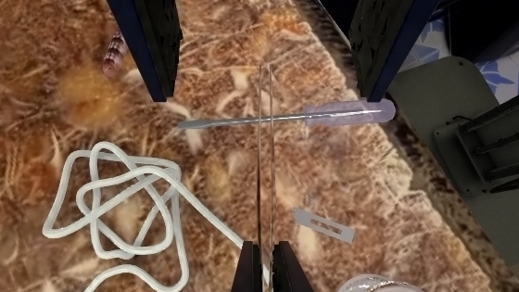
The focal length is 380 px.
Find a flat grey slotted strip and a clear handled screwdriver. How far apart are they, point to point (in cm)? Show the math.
Flat grey slotted strip: at (299, 215), depth ≈ 25.0 cm
Clear handled screwdriver: at (364, 108), depth ≈ 25.8 cm
Gap across the image ≈ 8.3 cm
Depth gap = 25.8 - 25.0 = 0.8 cm
Straight-line distance = √(gap across the image² + depth gap²) = √(8.3² + 0.8²) = 8.3 cm
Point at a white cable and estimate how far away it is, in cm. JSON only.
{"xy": [174, 171], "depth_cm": 23.6}
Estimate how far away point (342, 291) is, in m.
0.23
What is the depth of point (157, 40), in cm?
8.9
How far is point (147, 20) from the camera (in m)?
0.08
